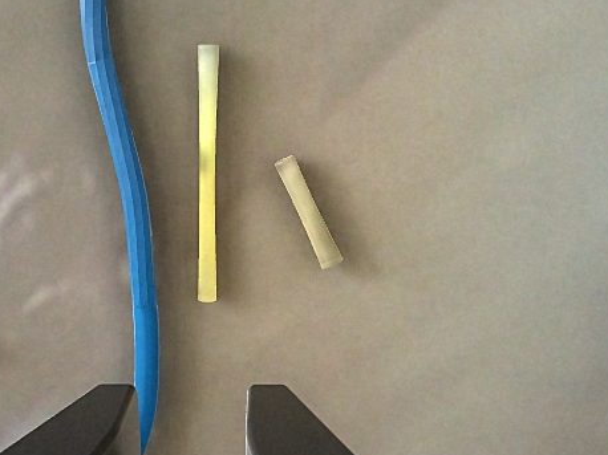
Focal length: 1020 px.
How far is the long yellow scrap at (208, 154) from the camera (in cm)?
14.3
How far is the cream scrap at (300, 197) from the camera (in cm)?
14.7
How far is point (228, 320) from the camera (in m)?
0.151
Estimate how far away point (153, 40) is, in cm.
14.3
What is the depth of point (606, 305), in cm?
14.9
